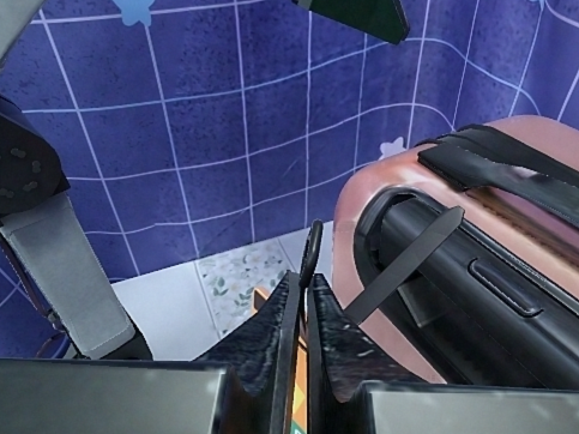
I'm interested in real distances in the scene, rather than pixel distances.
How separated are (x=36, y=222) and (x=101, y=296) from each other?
0.111 metres

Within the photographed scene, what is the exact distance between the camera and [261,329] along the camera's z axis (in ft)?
0.319

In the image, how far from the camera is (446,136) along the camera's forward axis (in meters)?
0.343

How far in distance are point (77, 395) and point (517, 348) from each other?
0.712 ft

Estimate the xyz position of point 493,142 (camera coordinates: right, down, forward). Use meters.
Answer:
(0.144, -0.053, 0.321)

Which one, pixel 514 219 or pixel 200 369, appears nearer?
pixel 200 369

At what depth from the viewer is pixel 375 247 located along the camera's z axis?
0.297 meters

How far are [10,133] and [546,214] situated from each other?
339 mm

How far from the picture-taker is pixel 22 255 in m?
0.384

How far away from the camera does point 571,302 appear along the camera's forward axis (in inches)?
7.92

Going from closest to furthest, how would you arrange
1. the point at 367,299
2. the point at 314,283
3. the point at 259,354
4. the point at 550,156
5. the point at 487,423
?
the point at 487,423, the point at 259,354, the point at 314,283, the point at 367,299, the point at 550,156

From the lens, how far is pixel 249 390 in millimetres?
62

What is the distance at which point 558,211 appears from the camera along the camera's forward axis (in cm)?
22.2

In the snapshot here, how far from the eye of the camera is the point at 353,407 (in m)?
0.040

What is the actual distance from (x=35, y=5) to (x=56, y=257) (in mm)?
198

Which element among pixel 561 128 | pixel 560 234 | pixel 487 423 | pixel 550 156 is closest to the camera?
pixel 487 423

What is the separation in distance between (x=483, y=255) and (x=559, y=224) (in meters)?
0.055

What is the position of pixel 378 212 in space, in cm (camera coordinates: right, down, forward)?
(5.5, -0.3, 28.3)

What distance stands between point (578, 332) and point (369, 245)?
5.03 inches

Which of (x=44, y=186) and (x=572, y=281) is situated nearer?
(x=572, y=281)

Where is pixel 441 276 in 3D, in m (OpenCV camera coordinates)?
(0.081, 0.031, 0.241)

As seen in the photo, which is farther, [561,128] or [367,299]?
[561,128]

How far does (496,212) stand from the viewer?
0.854ft
